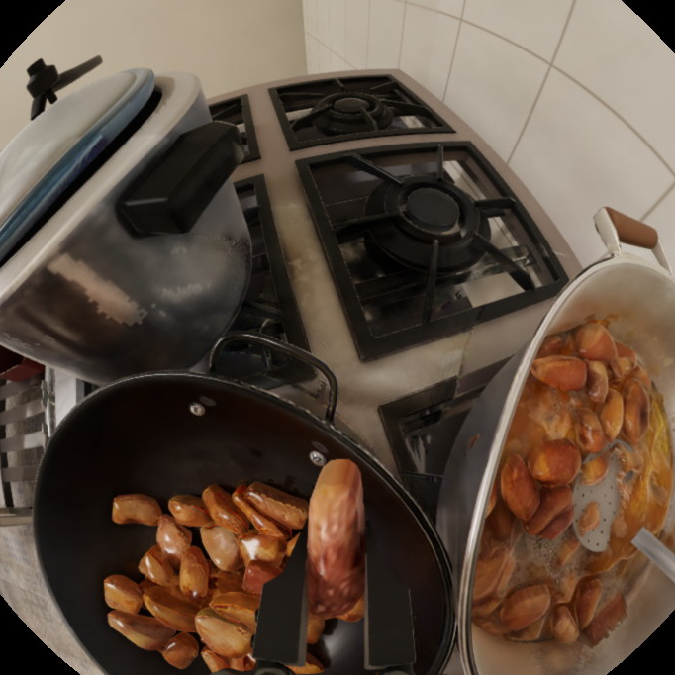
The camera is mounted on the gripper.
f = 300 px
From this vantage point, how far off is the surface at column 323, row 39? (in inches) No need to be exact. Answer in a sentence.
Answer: The depth at the surface at column 323, row 39 is 38 inches.
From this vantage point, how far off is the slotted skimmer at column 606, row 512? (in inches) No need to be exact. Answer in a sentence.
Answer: The depth at the slotted skimmer at column 606, row 512 is 6 inches.
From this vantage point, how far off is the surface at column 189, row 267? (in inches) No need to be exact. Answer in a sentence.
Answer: The depth at the surface at column 189, row 267 is 7 inches.
